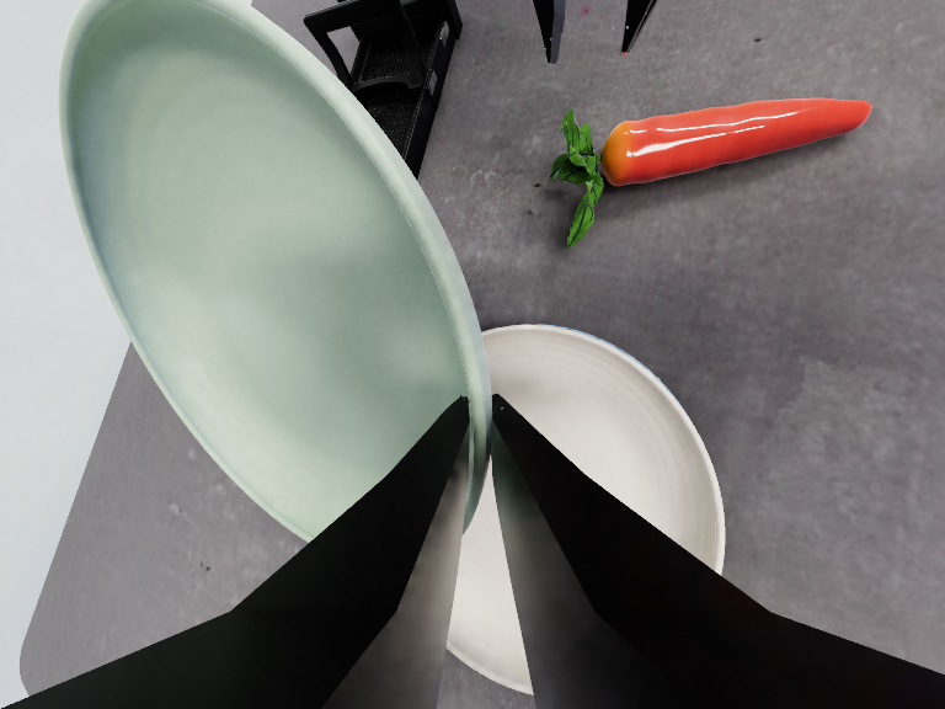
> Relative to the gripper, how far over to the left or right is the carrot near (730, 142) (centimeters)?
right by 15.3
> Would moving the gripper 32 cm in its pointing direction leave it still before the carrot?
nope
